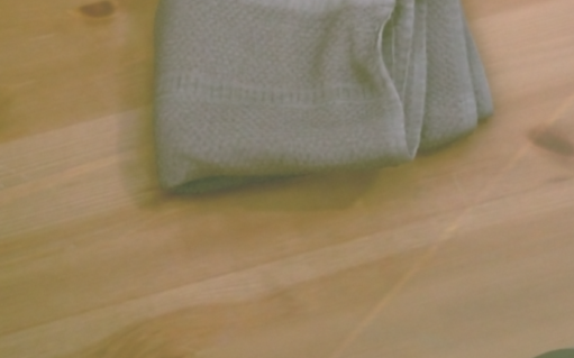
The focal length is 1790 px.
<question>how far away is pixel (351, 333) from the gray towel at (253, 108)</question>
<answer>16.3 cm.</answer>
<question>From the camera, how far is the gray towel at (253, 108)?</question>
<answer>119.1 cm.</answer>
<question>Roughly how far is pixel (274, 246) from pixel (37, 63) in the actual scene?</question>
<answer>22.1 cm.</answer>
